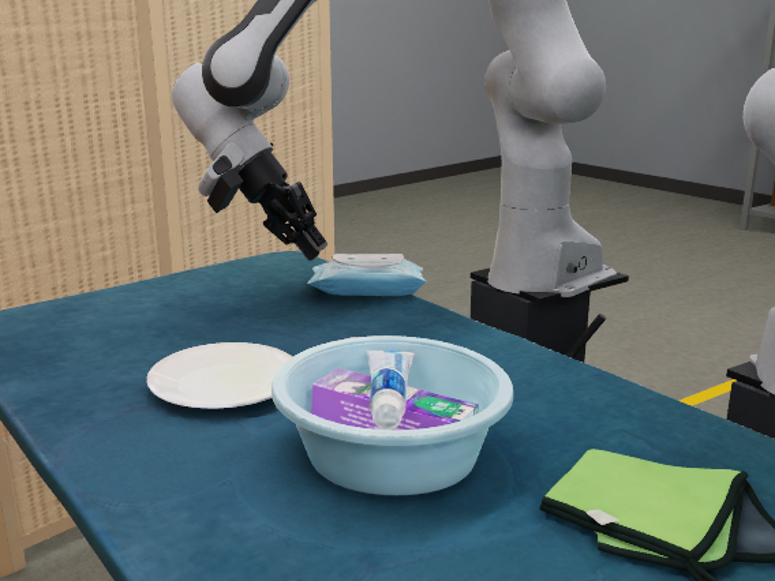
Which object has the greater depth, the green towel or the white round plate? Reply in plain English.
That's the white round plate.
The wet wipes — real length (cm)? Reply in plain English.
around 18.4 centimetres
which is nearer, the wet wipes or the basin
Reply in plain English.
Closer: the basin
